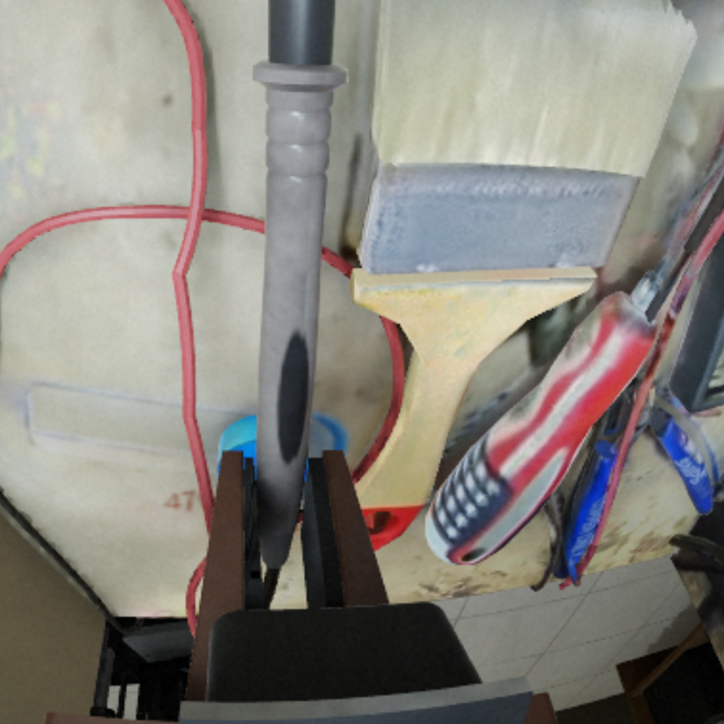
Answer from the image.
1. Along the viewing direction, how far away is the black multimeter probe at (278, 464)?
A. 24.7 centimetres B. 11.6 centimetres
B.
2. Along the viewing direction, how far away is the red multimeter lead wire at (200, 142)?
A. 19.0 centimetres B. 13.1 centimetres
B.
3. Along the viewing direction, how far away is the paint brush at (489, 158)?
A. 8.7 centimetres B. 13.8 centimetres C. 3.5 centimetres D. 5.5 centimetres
B.
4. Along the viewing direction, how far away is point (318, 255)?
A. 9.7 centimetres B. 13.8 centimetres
A.
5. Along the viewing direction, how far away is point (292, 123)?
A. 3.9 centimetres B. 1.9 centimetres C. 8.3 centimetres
C.
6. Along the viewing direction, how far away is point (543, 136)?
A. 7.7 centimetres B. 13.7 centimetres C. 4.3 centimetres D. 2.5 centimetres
B.
